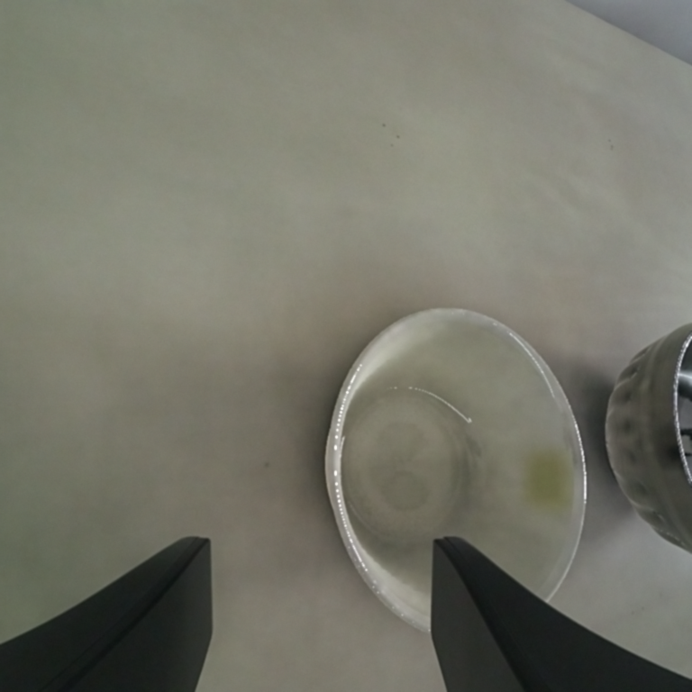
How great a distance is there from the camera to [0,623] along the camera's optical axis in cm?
17.2

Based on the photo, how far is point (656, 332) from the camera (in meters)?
0.38

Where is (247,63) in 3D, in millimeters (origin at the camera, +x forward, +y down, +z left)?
(267, -146, 51)

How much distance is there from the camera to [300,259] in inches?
10.06

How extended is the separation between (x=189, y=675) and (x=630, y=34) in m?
0.57

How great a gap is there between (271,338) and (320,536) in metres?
0.09

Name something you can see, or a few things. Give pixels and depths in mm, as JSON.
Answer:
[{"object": "pale bowl", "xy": [446, 455], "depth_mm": 260}]

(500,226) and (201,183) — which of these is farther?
(500,226)

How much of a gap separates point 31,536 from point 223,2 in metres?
0.27

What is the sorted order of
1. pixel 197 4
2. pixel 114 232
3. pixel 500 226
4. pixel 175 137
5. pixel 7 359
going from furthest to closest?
pixel 500 226
pixel 197 4
pixel 175 137
pixel 114 232
pixel 7 359

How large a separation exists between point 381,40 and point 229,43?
101mm

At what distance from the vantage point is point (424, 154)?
1.020 feet

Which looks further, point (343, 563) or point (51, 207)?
point (343, 563)

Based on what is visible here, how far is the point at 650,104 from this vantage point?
1.474 feet

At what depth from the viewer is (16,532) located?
0.18 m

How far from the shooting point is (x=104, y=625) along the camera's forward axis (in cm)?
6.7

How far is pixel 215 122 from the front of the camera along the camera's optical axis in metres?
0.25

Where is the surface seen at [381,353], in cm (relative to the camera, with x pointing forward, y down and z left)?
(20.6, 0.3, -1.4)
